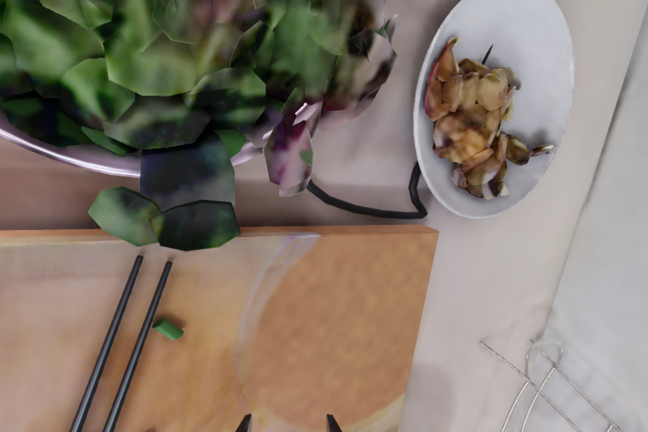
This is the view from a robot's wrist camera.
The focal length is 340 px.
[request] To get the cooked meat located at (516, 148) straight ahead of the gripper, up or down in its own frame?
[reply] Up.
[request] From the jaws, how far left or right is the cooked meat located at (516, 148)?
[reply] Right 0.187 m.
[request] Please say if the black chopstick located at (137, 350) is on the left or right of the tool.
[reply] Left.
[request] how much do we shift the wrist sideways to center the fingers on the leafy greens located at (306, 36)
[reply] Right 0.007 m.
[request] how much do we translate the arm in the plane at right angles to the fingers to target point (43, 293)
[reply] Left 0.110 m / up 0.047 m.
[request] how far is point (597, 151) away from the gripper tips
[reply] Approx. 0.433 m.
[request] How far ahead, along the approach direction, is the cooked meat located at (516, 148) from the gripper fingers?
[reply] Approx. 0.155 m.
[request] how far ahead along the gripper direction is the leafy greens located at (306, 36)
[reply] Approx. 0.021 m.
